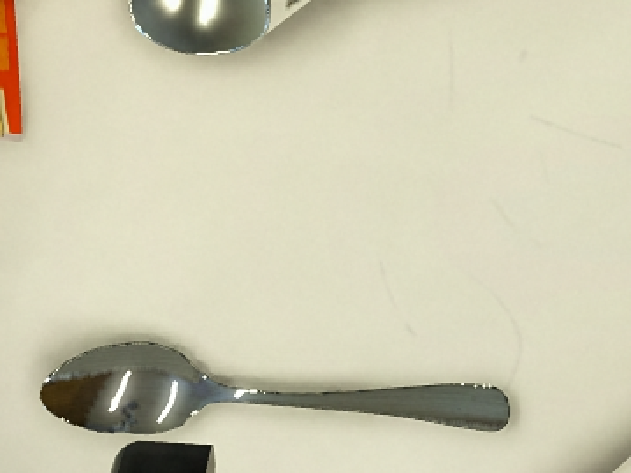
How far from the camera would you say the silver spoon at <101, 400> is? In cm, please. about 78.1 cm
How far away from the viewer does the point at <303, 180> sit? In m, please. about 0.743 m
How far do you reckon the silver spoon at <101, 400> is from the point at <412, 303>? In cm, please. about 12.8 cm
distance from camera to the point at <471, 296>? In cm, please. about 73.7 cm
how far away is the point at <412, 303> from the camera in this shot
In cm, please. about 74.4 cm
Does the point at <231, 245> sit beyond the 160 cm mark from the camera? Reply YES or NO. NO
